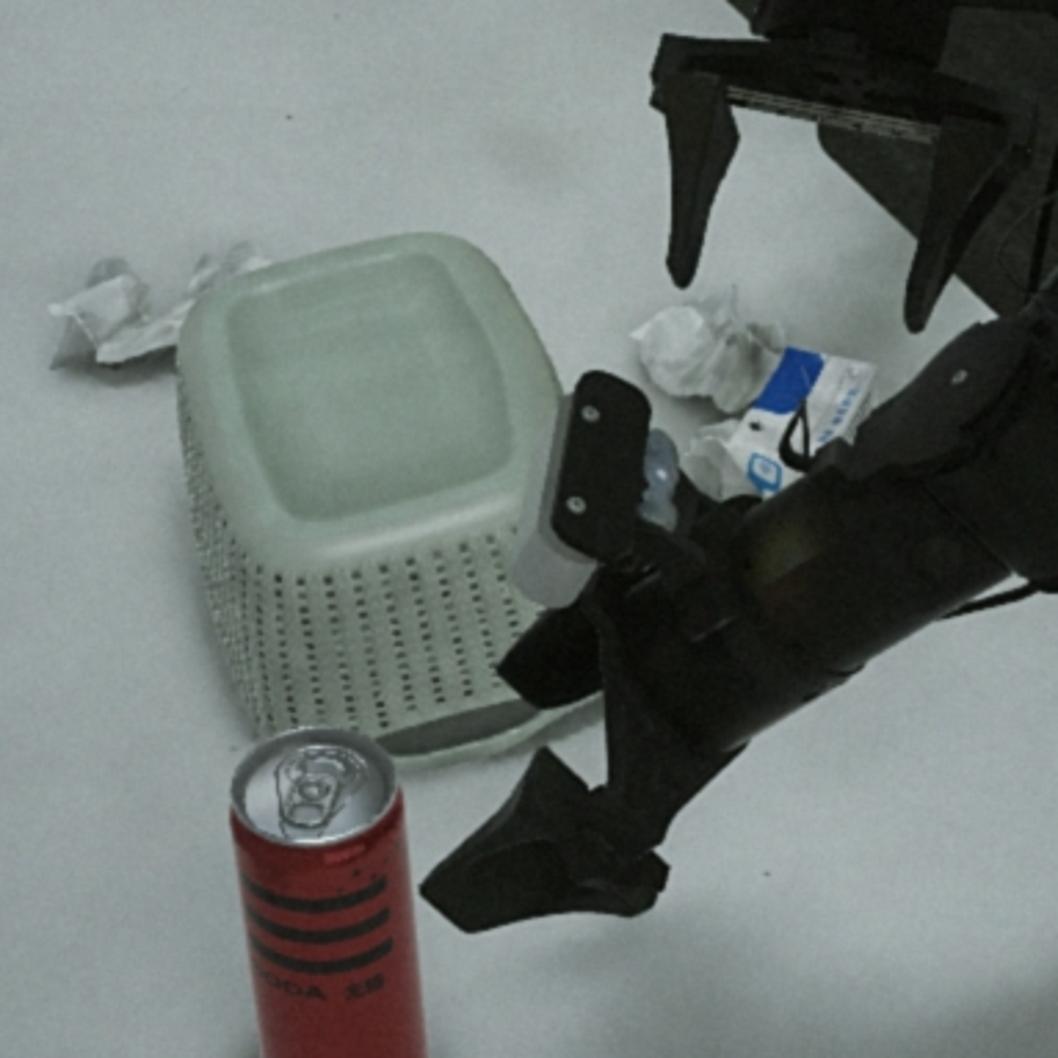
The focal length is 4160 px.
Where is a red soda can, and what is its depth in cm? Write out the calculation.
Location: (316, 929)
Opposite edges: (240, 905), (413, 888)
Span in the image = √((413 - 240)² + (905 - 888)²) = 174 px
Actual span ≈ 5.6 cm
Depth = focal length × actual span / span in the image = 4160 × 5.6 / 174 = 133.9 cm
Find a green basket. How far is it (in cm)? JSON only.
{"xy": [432, 435], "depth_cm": 153.1}
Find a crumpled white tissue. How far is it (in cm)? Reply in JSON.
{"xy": [120, 338], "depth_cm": 172.5}
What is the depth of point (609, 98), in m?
1.875
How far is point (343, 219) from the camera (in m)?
1.812
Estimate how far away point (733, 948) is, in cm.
146.4
